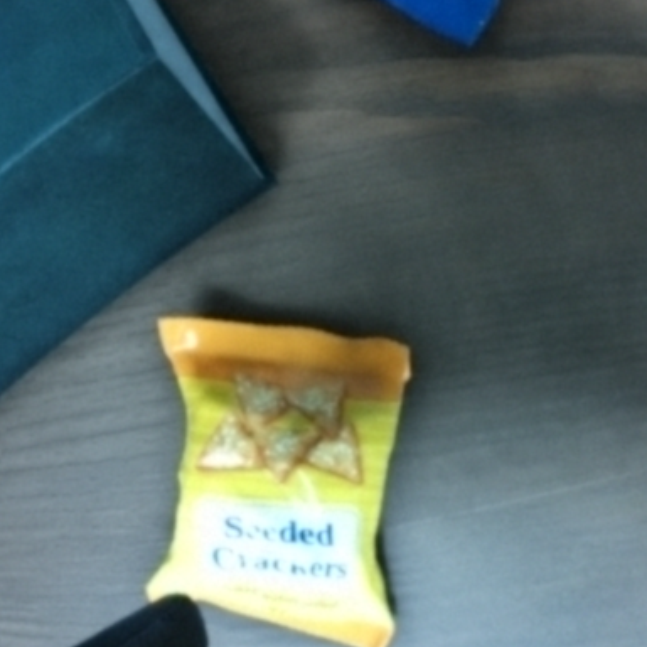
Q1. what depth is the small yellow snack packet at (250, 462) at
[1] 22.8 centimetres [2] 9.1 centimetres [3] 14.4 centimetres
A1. 3

